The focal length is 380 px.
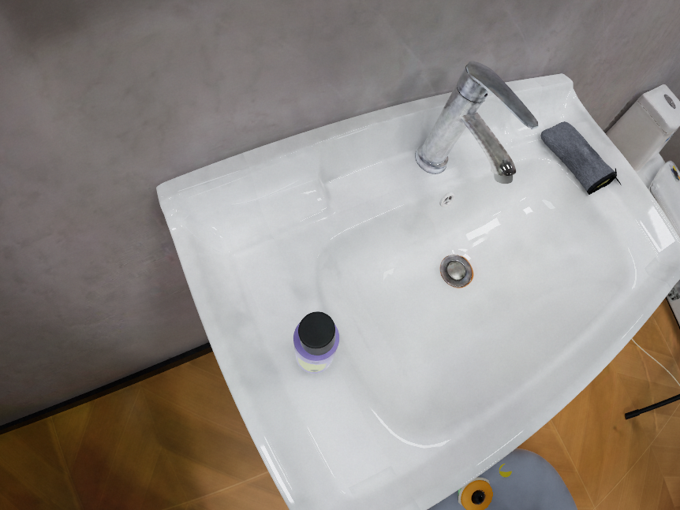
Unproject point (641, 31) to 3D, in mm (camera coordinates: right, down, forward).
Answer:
(759, -561, 609)

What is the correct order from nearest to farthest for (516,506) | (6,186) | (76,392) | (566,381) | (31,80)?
(31,80) → (6,186) → (566,381) → (516,506) → (76,392)

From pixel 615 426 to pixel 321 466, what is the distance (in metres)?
1.41

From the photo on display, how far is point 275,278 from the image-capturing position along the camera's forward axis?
0.47 meters

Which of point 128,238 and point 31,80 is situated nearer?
point 31,80

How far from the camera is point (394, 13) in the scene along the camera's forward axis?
0.37 meters

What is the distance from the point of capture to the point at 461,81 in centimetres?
40.5

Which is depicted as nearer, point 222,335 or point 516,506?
point 222,335

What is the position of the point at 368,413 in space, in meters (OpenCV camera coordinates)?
(0.031, 0.182, 0.405)

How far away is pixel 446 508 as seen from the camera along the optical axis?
818 mm

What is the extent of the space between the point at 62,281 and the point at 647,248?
3.381 ft

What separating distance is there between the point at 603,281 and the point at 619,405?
3.475 feet

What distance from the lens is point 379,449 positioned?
0.39 metres

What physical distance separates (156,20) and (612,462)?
70.17 inches

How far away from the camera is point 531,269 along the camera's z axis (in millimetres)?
631

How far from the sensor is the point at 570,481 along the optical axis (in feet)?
3.34

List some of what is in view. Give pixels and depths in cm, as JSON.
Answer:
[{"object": "gray cloth", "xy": [564, 143], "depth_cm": 59.3}, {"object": "purple bottle", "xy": [313, 362], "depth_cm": 34.7}, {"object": "tap lever", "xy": [474, 83], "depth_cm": 39.2}]

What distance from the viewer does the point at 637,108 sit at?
98.7 centimetres
